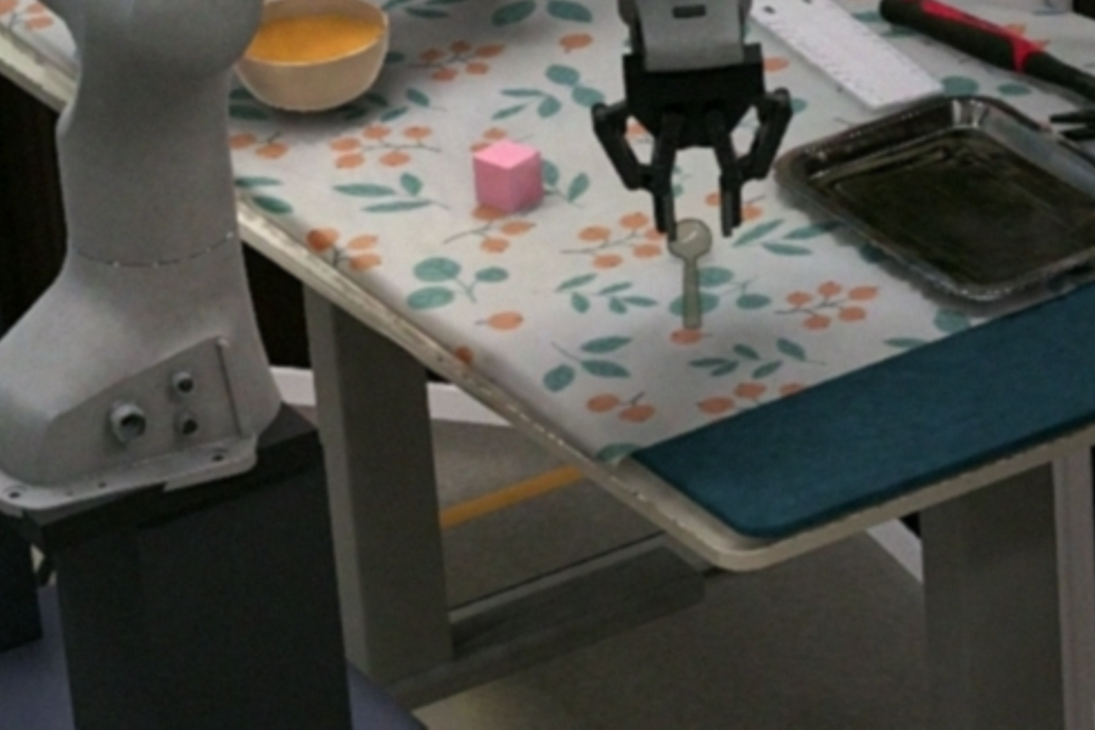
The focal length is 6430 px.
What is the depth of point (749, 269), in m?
4.350
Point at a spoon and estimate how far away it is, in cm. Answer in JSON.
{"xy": [695, 247], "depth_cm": 438.4}
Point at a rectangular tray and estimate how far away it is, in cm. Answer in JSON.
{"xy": [977, 189], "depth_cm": 442.2}
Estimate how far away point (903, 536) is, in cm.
532.5
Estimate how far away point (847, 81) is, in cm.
458.0
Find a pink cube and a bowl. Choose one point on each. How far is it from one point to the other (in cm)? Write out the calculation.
Pink cube: pixel (520, 171), depth: about 444.7 cm
Bowl: pixel (328, 36), depth: about 463.2 cm
Offset across the image: about 16.5 cm
Depth offset = 463.2 - 444.7 = 18.5 cm
Total distance = sqrt(offset across the image^2 + depth offset^2) = sqrt(16.5^2 + 18.5^2) = 24.8 cm
